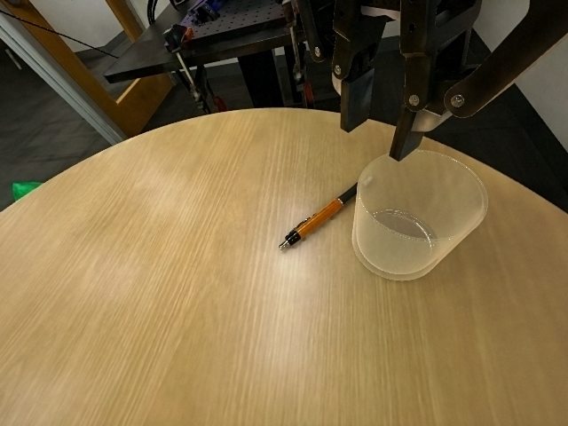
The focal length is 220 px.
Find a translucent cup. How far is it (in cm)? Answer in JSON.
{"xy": [411, 219], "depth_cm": 23.6}
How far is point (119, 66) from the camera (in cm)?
47.5
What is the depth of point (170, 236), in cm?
29.5
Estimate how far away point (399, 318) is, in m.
0.195
